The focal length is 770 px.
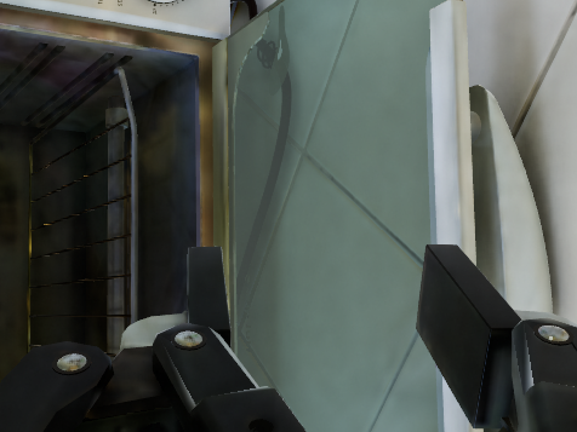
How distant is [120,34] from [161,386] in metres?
0.290

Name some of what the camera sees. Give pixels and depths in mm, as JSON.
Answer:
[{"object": "oven rack", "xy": [132, 276], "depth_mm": 367}]

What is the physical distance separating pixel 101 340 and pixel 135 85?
179 mm

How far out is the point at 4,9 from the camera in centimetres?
34.4

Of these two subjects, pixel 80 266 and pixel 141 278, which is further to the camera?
pixel 80 266

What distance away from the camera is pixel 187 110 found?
1.368 ft

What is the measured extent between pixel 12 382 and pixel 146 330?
3.0 centimetres

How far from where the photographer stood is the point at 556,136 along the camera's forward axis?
0.257 meters

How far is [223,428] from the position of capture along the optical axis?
9.4 centimetres

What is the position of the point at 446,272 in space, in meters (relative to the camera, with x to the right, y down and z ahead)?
(0.031, 0.011, 0.157)

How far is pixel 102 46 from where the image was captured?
0.384 metres

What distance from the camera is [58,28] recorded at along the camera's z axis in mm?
358

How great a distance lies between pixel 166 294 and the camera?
16.85 inches

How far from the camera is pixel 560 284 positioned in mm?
253

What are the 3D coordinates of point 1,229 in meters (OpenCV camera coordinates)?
(-0.200, 0.009, 0.520)

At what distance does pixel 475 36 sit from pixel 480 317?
172mm
